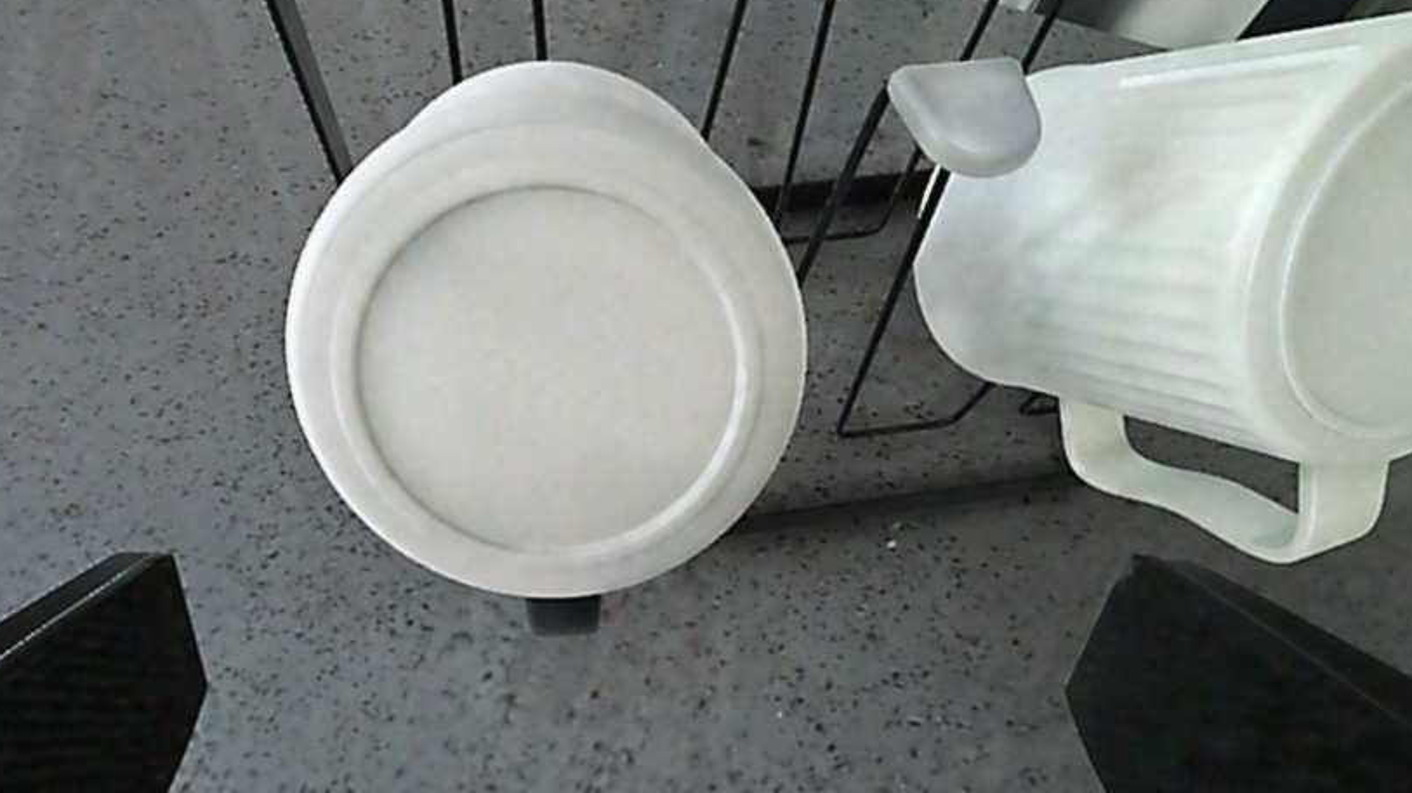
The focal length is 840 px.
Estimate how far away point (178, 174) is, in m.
0.323
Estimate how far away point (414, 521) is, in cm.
14.7
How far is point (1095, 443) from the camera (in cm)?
23.6
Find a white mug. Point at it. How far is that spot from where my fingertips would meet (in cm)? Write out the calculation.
Where the fingertips would meet: pixel (640, 613), depth: about 9.3 cm
White mug: pixel (471, 399), depth: about 13.9 cm
Forward = object depth - fingertip depth = 13.9 - 9.3 = 4.6 cm
Right of the fingertips: about -2.7 cm
Down from the fingertips: about -3.0 cm
Straight-line distance = sqrt(forward^2 + right^2 + down^2) = sqrt(4.6^2 + (-2.7)^2 + (-3.0)^2) = 6.1 cm
